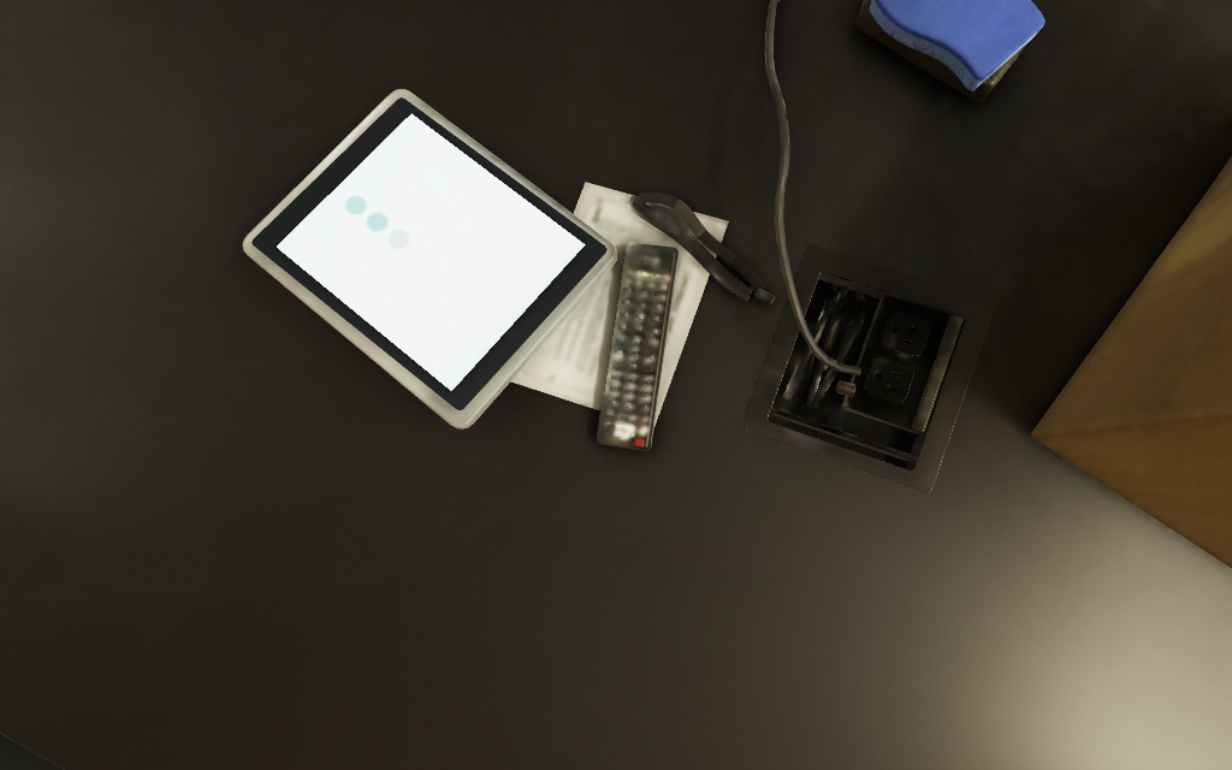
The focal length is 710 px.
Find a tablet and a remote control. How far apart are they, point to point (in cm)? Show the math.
Tablet: at (436, 291), depth ≈ 58.5 cm
Remote control: at (641, 383), depth ≈ 59.8 cm
Difference across the image ≈ 18.5 cm
Depth difference = 59.8 - 58.5 = 1.3 cm
Straight-line distance = sqrt(difference across the image^2 + depth difference^2) = sqrt(18.5^2 + 1.3^2) = 18.5 cm
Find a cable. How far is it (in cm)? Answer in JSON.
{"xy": [768, 42], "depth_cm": 59.1}
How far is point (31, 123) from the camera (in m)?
0.755
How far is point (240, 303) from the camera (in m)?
0.692
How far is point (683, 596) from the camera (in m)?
0.594
